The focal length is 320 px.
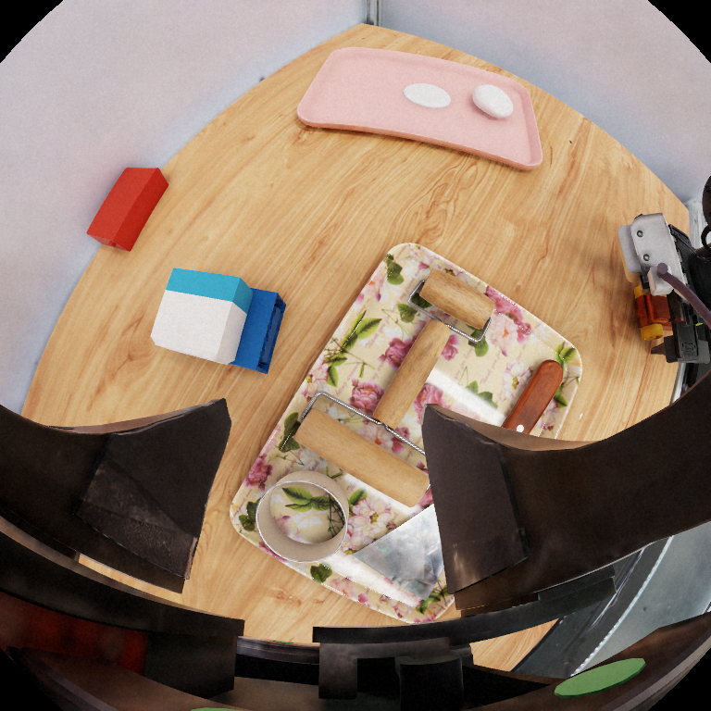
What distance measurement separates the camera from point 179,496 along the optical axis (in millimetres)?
81

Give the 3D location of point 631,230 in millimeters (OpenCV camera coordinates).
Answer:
(211, -96, 163)

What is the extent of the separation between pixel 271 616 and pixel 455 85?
68.9 cm

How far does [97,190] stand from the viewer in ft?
0.864

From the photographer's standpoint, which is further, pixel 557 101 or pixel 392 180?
pixel 557 101

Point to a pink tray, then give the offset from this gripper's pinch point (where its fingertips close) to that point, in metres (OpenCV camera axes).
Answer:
(370, 87), offset (0.034, -0.381, 0.201)

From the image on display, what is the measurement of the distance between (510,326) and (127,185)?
451 millimetres

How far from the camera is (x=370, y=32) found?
0.362 meters

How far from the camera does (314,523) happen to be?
0.242m

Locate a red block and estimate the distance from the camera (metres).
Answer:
(121,209), 0.266 metres

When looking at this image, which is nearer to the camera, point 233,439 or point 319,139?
point 233,439

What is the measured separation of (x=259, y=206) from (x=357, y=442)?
250 mm

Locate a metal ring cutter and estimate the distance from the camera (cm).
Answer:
[292,546], 22.6 cm

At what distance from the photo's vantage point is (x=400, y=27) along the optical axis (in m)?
0.391

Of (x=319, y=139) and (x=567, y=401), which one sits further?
(x=319, y=139)

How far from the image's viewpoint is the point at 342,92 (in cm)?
32.1

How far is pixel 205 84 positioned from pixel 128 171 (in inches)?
6.42

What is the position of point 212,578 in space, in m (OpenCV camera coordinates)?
(-0.140, 0.219, 0.235)

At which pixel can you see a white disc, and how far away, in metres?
[432,96], 0.313 metres

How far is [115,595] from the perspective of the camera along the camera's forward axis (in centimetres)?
1.4

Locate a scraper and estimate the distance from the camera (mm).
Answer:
(407, 551), 231 mm

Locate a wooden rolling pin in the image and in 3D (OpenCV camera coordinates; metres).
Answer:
[379,468], at (0.017, 0.082, 0.220)

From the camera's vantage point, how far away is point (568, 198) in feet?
0.963
